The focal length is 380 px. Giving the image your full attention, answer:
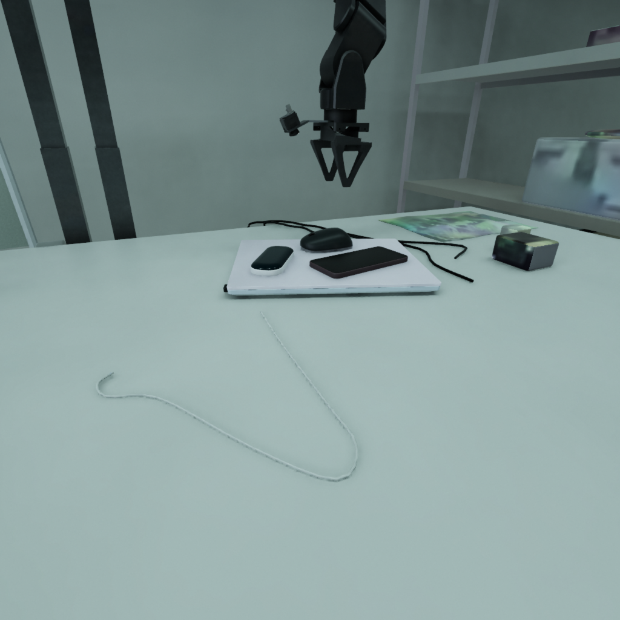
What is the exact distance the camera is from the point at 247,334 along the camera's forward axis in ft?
1.46

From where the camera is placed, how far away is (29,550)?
0.22 m

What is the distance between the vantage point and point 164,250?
0.74 metres

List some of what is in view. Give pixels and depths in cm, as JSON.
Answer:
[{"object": "black computer mouse", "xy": [324, 237], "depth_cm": 66.8}, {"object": "small black remote", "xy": [280, 259], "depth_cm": 59.0}, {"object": "black phone", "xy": [341, 261], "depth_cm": 60.0}, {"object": "dark rectangular box", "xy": [542, 254], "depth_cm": 64.9}]

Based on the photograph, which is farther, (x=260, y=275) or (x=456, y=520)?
(x=260, y=275)

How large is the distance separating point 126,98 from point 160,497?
2.09 meters

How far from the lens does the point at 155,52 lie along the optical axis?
178.7 cm

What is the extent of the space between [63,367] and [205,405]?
16.7 cm

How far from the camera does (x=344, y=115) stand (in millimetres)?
622

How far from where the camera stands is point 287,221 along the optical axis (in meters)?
0.93

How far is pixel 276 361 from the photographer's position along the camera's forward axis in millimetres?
396

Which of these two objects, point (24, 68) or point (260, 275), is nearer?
point (260, 275)

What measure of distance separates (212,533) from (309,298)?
1.162 feet

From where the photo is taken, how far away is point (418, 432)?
30.6cm

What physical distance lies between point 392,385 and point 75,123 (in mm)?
2064

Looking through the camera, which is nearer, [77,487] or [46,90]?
[77,487]

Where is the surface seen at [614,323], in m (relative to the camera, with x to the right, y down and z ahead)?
(0.390, 0.017, 0.482)

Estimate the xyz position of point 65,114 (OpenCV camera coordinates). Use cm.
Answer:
(-113.0, -90.1, 173.6)
